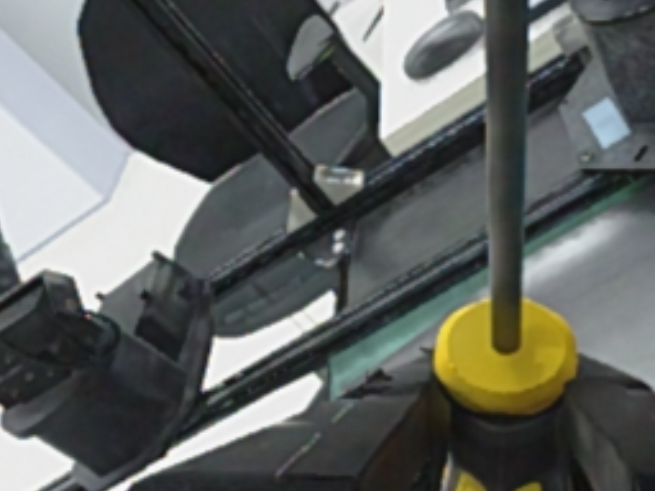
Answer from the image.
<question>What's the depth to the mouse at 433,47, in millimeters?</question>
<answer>897 millimeters</answer>
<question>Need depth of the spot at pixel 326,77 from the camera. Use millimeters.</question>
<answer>1762 millimeters</answer>
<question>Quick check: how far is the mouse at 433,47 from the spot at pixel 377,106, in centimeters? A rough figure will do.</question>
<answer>49 centimeters</answer>
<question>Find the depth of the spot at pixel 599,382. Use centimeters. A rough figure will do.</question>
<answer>13 centimeters</answer>
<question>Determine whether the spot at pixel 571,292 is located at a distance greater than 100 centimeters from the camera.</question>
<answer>no</answer>
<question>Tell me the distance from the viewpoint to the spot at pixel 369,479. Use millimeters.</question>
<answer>98 millimeters</answer>
